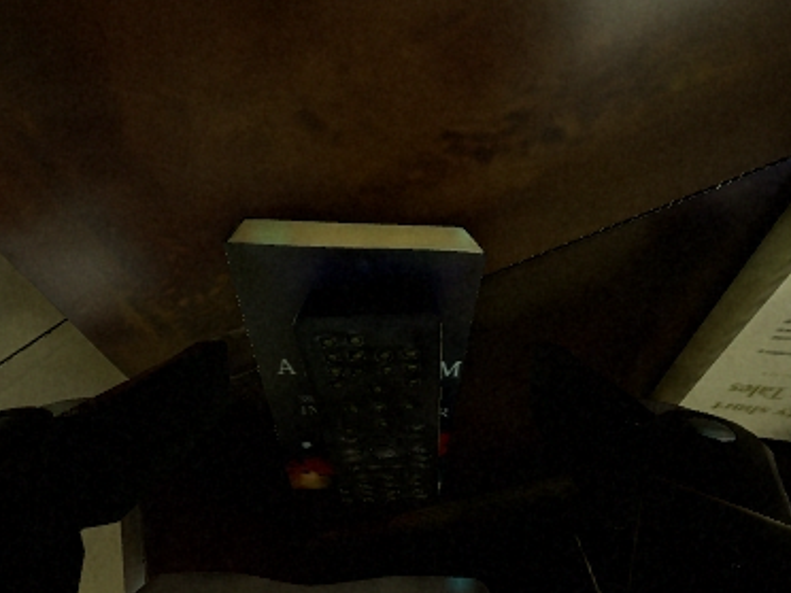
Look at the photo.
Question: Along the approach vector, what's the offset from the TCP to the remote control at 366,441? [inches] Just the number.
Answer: 1.7

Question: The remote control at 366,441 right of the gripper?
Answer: no

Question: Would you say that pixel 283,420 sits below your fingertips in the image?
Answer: yes

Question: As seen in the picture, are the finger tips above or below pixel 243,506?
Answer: above

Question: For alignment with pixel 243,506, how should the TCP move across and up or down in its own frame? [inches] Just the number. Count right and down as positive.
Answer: (-5.0, 7.1)

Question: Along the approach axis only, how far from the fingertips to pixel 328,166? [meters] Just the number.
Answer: 0.063

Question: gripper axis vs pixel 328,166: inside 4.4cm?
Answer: no

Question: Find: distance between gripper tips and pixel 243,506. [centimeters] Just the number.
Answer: 25.6

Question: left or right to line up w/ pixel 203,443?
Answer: left

